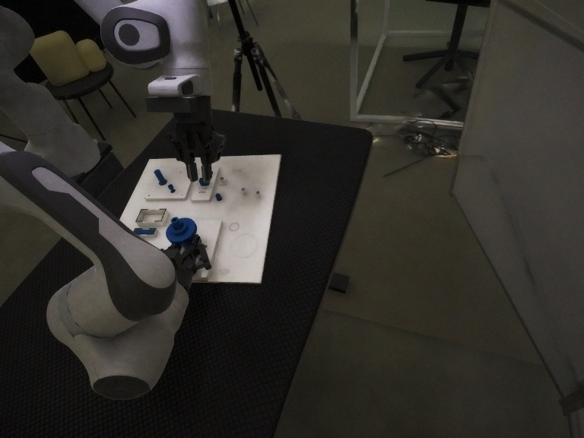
Input: What's the spatial distance between the large blue gear located at (172, 236) and the light stand located at (250, 51)?
Output: 2.3 feet
Input: Along the viewing direction, how far away is the surface at (423, 101)?
Output: 7.3 feet
Input: Please report the distance between the lens and the surface at (354, 389).
Output: 4.1 feet
Input: Depth of the light stand located at (250, 51) from the viewer?
Output: 3.6 feet
Input: From where the camera sits, does the seat located at (82, 87) lie nearer than the large blue gear located at (172, 236)?
Output: no
Input: Out of the surface at (477, 278) and the office chair located at (419, 84), which one is the farther away?
Output: the office chair located at (419, 84)
